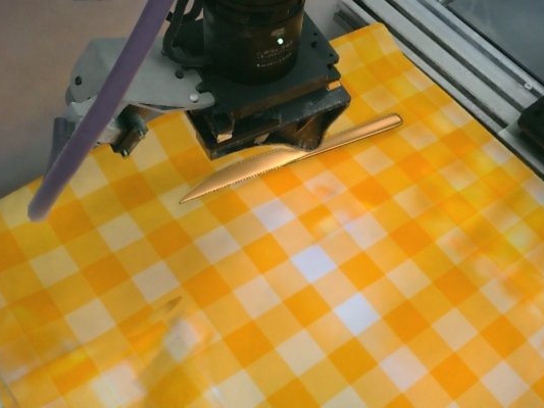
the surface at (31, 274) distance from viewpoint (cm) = 47
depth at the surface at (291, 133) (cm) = 46
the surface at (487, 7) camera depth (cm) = 71
